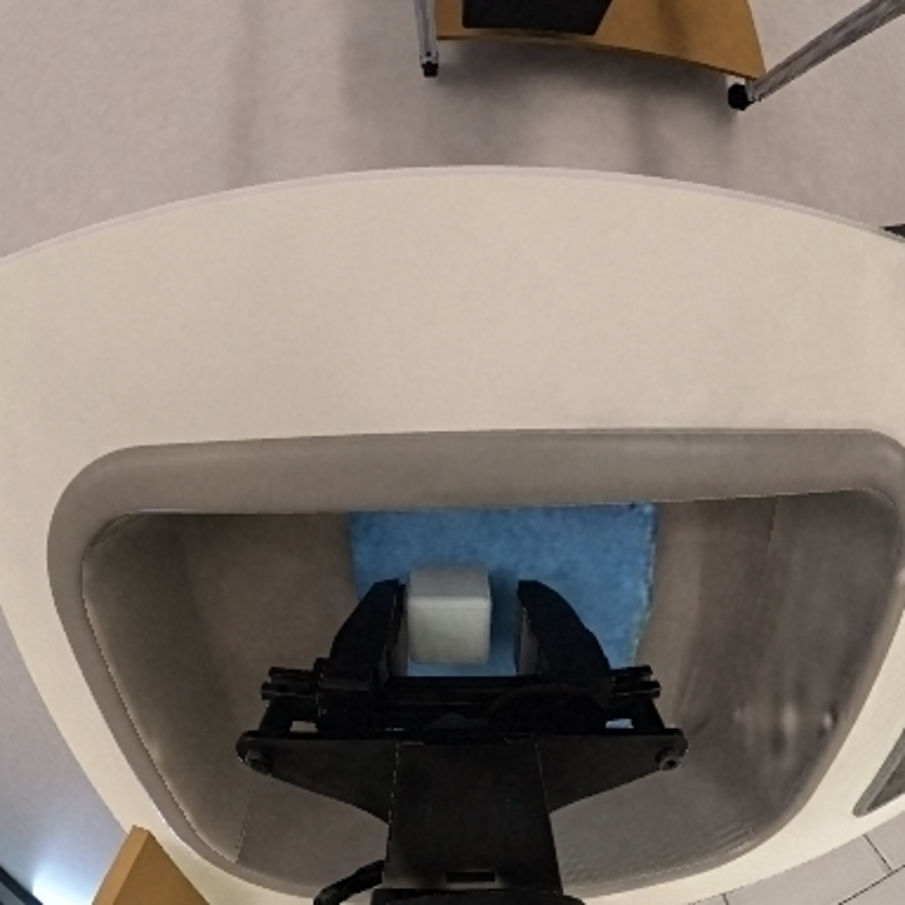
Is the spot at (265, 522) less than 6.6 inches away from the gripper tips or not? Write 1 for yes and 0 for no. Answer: 1
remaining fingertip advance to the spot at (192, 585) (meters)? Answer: 0.008
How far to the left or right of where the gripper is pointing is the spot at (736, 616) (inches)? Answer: right: 4.6
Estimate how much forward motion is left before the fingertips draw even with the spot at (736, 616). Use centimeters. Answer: 1.7
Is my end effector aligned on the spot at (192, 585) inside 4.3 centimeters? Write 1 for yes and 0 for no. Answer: 0
